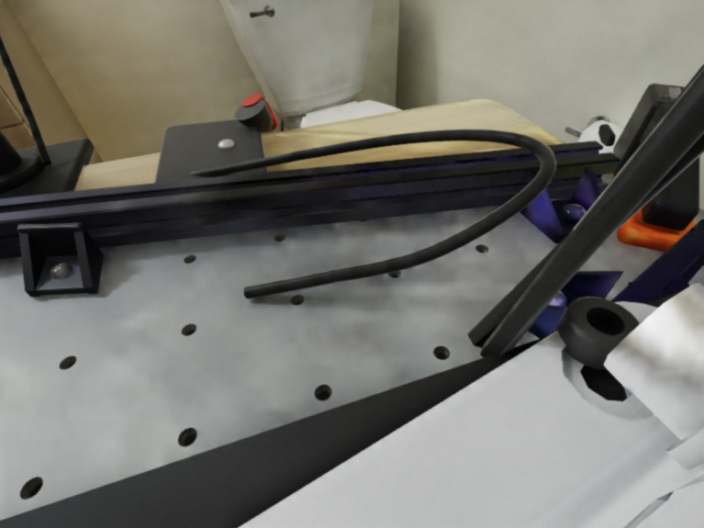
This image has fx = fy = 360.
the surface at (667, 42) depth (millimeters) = 749
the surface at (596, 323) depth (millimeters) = 72
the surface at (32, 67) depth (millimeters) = 849
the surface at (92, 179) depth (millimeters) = 236
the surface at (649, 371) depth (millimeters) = 36
